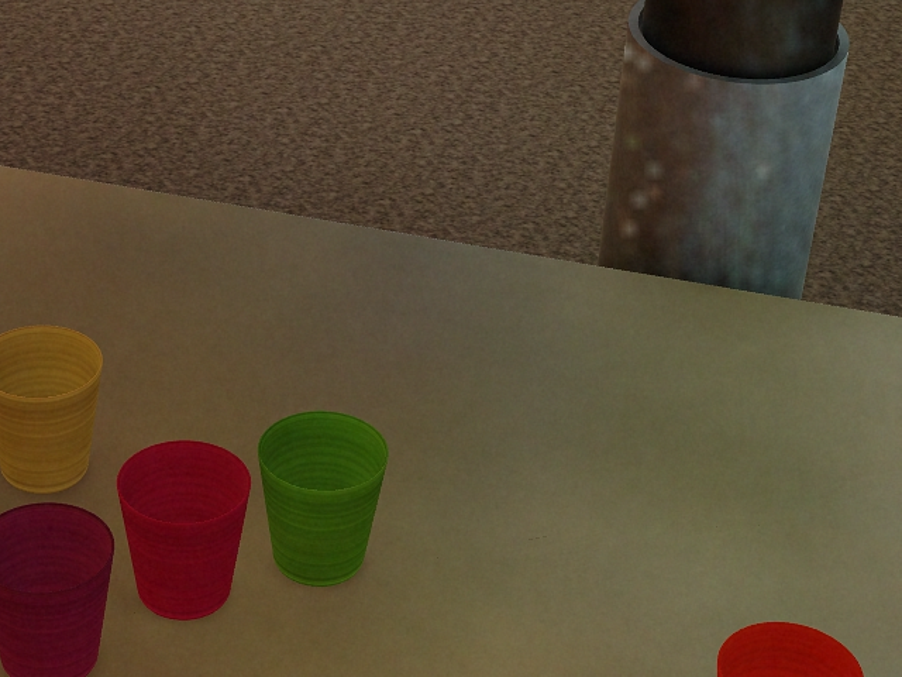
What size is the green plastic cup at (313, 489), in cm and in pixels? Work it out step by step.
Physical size ≈ 10.1 cm
Opposite edges: (292, 579), (332, 412)
Size in pixels = √((332 - 292)² + (579 - 412)²) = 172 px
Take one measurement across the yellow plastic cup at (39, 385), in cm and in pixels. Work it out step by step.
Physical size ≈ 10.3 cm
Opposite edges: (39, 326), (39, 493)
Size in pixels = 493 - 326 = 167 px
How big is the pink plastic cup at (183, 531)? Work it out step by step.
Physical size ≈ 10.3 cm
Opposite edges: (183, 440), (183, 620)
Size in pixels = 620 - 440 = 180 px
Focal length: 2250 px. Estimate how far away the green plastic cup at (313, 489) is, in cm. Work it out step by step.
Depth = focal length × physical size / size in pixels = 2250 × 10.1 / 172 = 132.1 cm
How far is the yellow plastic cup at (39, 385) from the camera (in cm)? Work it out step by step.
Depth = focal length × physical size / size in pixels = 2250 × 10.3 / 167 = 138.8 cm
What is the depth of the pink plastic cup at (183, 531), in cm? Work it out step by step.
Depth = focal length × physical size / size in pixels = 2250 × 10.3 / 180 = 128.8 cm
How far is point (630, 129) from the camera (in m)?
1.634
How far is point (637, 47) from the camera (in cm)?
160.0
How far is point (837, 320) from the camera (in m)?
1.574
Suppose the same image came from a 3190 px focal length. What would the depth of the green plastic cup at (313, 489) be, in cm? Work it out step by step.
Depth = focal length × physical size / size in pixels = 3190 × 10.1 / 172 = 187.3 cm
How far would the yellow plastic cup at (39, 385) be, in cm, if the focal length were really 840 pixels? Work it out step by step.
Depth = focal length × physical size / size in pixels = 840 × 10.3 / 167 = 51.8 cm
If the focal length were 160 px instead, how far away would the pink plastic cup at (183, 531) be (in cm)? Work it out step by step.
Depth = focal length × physical size / size in pixels = 160 × 10.3 / 180 = 9.2 cm
